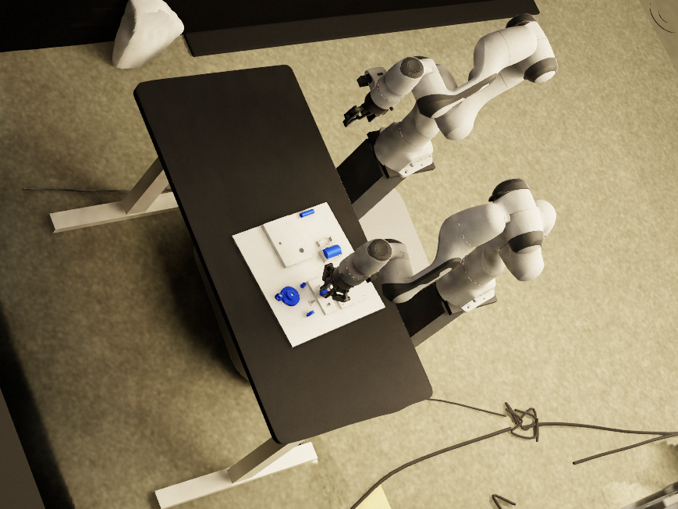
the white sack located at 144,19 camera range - 5.2 m
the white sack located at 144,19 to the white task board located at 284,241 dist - 1.3 m
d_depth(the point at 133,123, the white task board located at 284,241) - 1.0 m
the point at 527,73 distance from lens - 4.4 m
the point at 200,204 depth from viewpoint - 4.4 m
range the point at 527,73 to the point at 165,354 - 1.6 m
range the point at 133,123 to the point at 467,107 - 1.5 m
